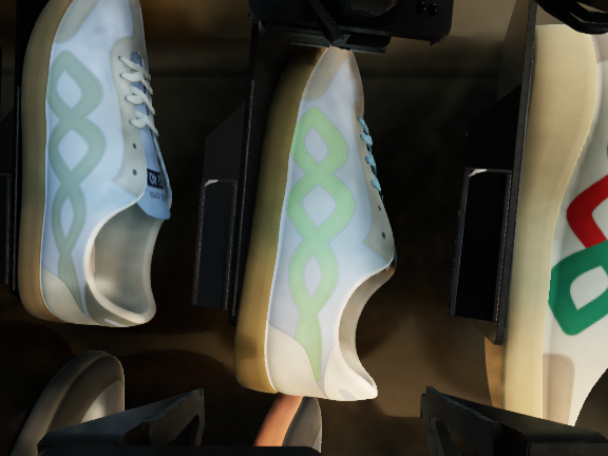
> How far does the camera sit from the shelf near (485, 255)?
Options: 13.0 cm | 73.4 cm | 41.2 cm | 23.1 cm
23.1 cm
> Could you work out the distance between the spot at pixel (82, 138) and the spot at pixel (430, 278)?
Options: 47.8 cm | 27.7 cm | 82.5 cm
27.7 cm
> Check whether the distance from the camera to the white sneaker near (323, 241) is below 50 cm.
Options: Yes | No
Yes
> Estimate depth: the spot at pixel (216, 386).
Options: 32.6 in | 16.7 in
16.7 in
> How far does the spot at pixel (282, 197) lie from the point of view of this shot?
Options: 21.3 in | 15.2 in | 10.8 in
10.8 in
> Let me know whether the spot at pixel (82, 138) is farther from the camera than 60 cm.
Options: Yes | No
No
